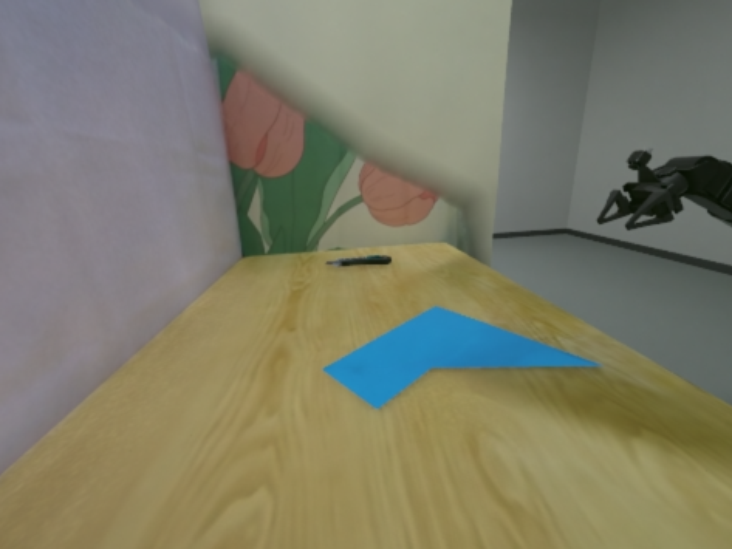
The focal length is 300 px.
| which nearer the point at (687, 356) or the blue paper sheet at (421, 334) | the blue paper sheet at (421, 334) |
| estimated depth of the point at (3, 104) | 260 mm |
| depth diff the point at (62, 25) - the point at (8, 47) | 57 mm |
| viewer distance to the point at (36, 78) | 291 mm |
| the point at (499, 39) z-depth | 718 mm |
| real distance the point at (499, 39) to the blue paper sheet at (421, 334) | 794 mm |
